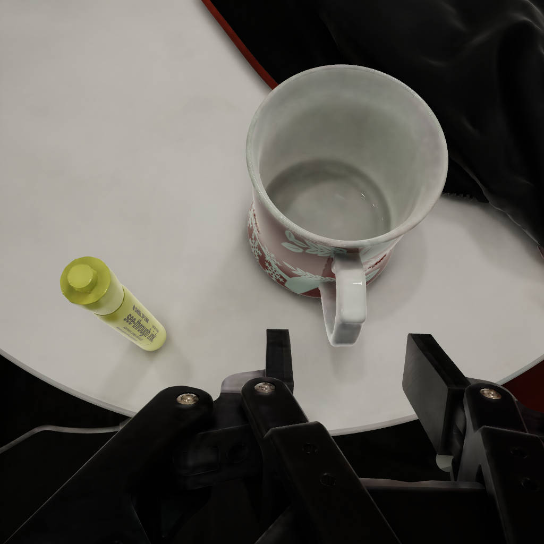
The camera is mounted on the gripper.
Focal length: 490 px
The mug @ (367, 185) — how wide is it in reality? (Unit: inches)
3.2 in
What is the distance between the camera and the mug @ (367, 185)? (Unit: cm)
30.9 cm
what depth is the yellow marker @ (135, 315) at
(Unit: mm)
217 mm
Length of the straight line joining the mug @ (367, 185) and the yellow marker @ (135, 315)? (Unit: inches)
6.6 in
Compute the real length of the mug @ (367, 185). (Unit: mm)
124 mm
